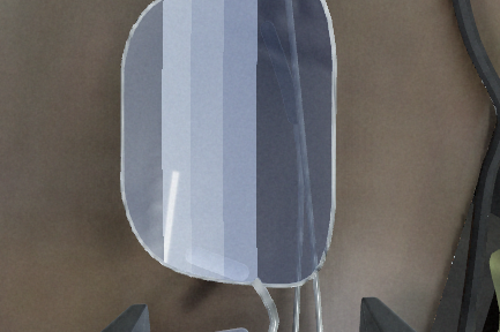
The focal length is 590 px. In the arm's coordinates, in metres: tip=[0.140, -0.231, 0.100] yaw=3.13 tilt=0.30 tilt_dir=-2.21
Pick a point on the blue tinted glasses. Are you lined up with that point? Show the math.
Blue tinted glasses: pixel (192, 202)
Where the gripper would land: (240, 283)
Error right in the picture ≈ -0.011 m
Error up in the picture ≈ 0.023 m
Picture right, in the arm's axes = (cos(yaw), sin(yaw)) = (cos(3.13), sin(3.13)) = (-1.000, 0.012)
Picture up, in the arm's axes = (-sin(yaw), cos(yaw)) = (-0.012, -1.000)
Move = error right × picture right + error up × picture up = -0.011 × (-1.000, 0.012) + 0.023 × (-0.012, -1.000) = (0.011, -0.023) m
Target = tip + move = (0.140, -0.231) + (0.011, -0.023) = (0.151, -0.254) m
Length of the move = √(0.011² + (-0.023)²) = 0.025 m
Lined up (within 0.02 m)? 0.025 ≥ 0.02, so no
